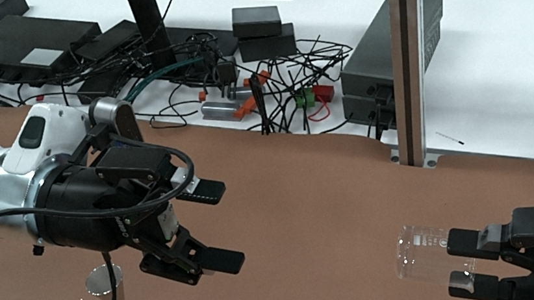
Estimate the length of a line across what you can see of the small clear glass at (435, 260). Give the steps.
Physical span ≈ 4.3 cm
Edge pixels: (431, 283), (442, 228)
Span in pixels = √((442 - 431)² + (283 - 228)²) = 56 px
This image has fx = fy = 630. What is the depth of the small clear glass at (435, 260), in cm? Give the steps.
Depth = focal length × physical span / span in pixels = 630 × 4.3 / 56 = 48.4 cm
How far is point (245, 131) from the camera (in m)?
1.18
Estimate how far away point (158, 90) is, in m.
1.32
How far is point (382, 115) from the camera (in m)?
1.13
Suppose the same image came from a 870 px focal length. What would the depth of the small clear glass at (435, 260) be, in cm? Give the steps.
Depth = focal length × physical span / span in pixels = 870 × 4.3 / 56 = 66.8 cm
